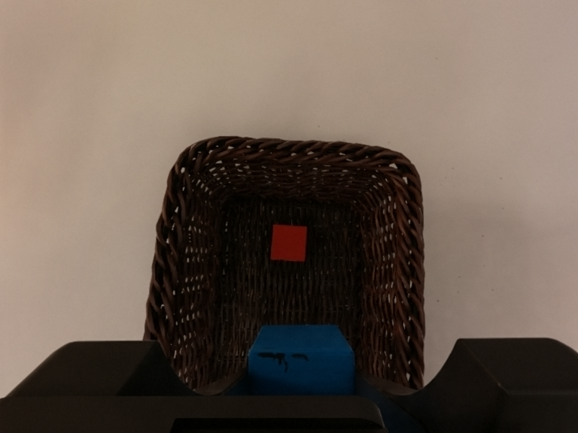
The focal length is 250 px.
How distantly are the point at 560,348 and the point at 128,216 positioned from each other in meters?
0.305

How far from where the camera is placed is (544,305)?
236 mm

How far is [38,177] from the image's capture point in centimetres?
26.6

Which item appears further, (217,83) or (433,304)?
(217,83)

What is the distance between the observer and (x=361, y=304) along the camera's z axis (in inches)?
8.83

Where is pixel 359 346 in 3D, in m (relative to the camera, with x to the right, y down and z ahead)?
(0.065, 0.120, 0.226)

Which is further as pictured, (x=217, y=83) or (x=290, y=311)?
(x=217, y=83)

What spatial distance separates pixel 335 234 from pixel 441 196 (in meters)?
0.121

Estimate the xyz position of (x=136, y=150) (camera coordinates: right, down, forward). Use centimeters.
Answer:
(-16.6, -7.2, 26.8)

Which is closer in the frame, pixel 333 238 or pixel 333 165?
pixel 333 165

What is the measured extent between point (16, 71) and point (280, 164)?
13.53 inches

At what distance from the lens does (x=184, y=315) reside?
198mm

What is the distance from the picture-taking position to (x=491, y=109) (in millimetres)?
267

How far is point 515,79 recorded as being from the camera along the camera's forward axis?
27.2 cm

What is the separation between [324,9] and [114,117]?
0.274 meters

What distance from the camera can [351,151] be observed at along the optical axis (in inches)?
7.68

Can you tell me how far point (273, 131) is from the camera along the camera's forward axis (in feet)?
0.880

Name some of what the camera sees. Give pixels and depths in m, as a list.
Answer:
- dark brown woven basket (287, 274): 0.228 m
- small red block (293, 241): 0.205 m
